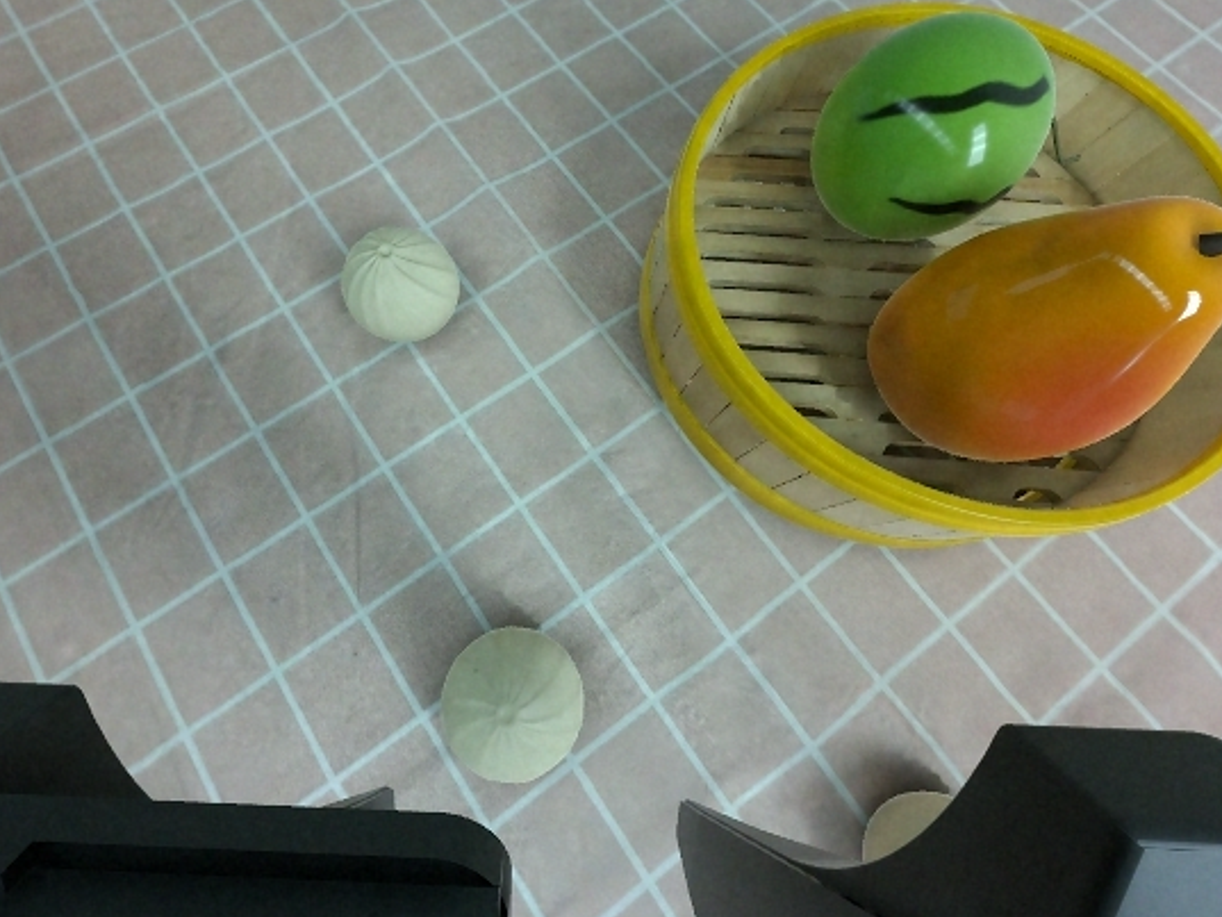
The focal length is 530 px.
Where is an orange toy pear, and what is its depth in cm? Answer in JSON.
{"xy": [1095, 360], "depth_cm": 14.8}
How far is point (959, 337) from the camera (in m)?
0.17
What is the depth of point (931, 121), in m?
0.17
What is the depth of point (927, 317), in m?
0.18
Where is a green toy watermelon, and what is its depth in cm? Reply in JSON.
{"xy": [927, 101], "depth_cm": 17.4}
